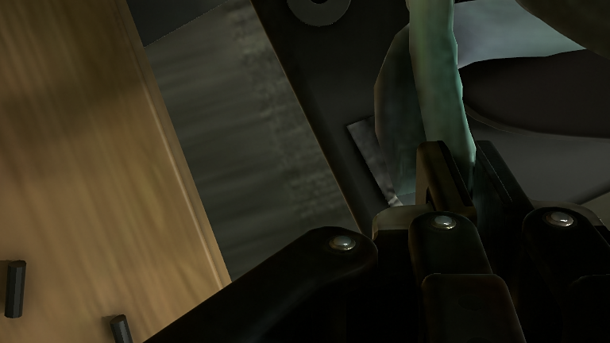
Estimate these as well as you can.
**What is the depth value of the spot at (63, 92)? [centimeters] Just the number.**
35.6

**Which has the larger distance to the camera, the spot at (427, 205) or the spot at (146, 18)?**
spot at (146, 18)

**Checking: how far is the spot at (199, 192) from my camera right now? [centimeters] Just the number.**
108.2

**Depth reading at the black cylinder near (12, 311)? [centimeters] Just the number.**
36.5

**How far into the scene is the spot at (148, 136), counting from the camera? [centimeters] Just the number.**
36.2

**Measure how far the black cylinder near (12, 311) and the spot at (72, 159) are from each other. [centimeters] Just the number.**
8.4

